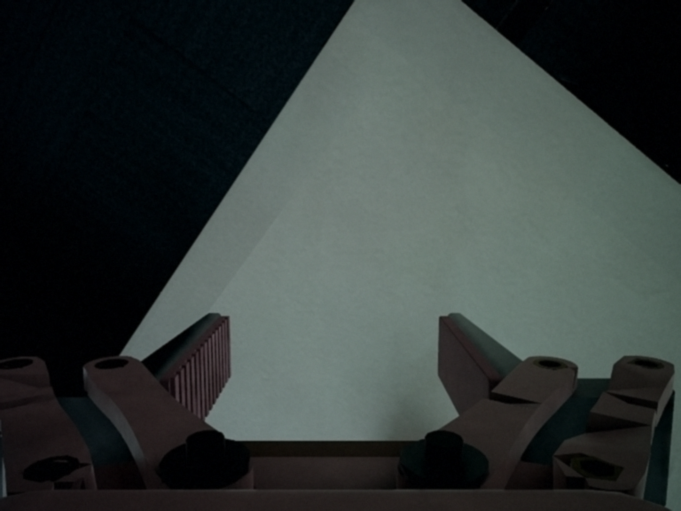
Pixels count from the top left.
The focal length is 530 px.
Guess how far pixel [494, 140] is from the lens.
24.3 cm.
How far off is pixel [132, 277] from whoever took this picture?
123.7 cm.
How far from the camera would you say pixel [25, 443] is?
7.2 cm.
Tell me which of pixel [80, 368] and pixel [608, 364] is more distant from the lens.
Pixel [80, 368].
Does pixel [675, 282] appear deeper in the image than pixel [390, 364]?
No.
